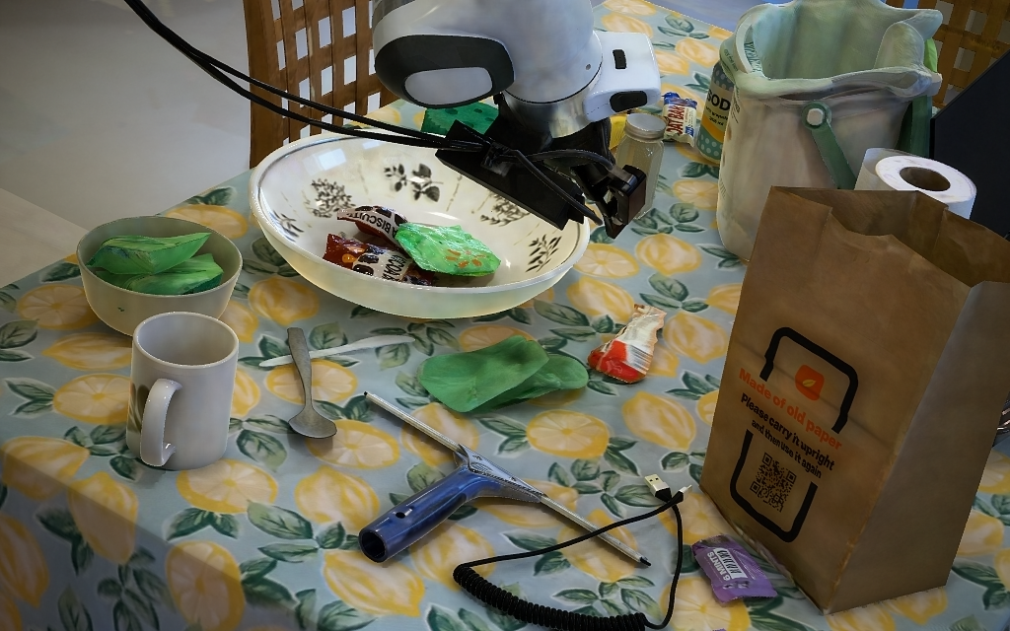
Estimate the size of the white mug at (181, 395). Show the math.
Real span: about 12.8 cm
Endpoints: (176, 470), (187, 312)
Span in the image = sqrt((187 - 176)^2 + (470 - 312)^2) = 158 px
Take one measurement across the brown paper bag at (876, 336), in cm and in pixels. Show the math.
Real span: about 33.6 cm
Endpoints: (814, 604), (910, 190)
Span in the image = sqrt((910 - 814)^2 + (604 - 190)^2) = 425 px
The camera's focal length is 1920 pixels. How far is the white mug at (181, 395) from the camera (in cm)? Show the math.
Depth = focal length * real span / span in the image = 1920 * 12.8 / 158 = 155.5 cm
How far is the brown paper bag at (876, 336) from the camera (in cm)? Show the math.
Depth = focal length * real span / span in the image = 1920 * 33.6 / 425 = 151.8 cm
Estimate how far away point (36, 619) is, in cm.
157.2
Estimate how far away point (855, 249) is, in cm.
144.0
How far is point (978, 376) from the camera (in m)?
1.453
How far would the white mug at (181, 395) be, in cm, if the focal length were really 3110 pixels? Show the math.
Depth = focal length * real span / span in the image = 3110 * 12.8 / 158 = 251.9 cm
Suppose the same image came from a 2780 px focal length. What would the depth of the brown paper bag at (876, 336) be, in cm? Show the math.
Depth = focal length * real span / span in the image = 2780 * 33.6 / 425 = 219.8 cm
